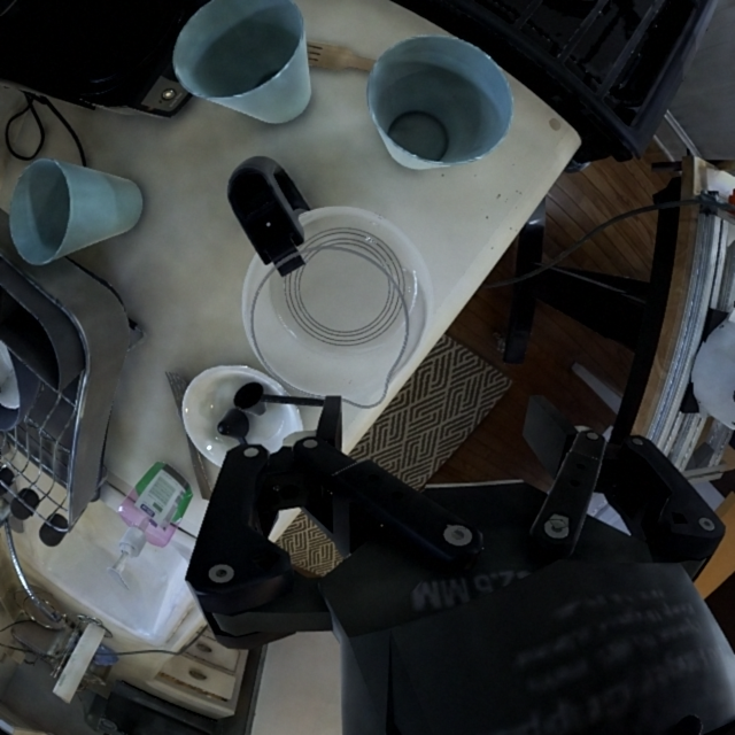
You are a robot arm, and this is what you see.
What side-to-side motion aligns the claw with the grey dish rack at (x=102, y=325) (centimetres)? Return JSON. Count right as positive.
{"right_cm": -26.5}

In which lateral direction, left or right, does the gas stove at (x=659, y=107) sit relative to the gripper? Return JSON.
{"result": "right"}

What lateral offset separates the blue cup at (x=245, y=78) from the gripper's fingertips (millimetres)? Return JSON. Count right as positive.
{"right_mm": -139}

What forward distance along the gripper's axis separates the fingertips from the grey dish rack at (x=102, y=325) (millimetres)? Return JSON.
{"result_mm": 107}

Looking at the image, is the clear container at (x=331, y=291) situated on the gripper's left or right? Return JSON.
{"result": "left"}

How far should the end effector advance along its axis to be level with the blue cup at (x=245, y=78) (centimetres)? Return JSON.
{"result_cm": 16.2}

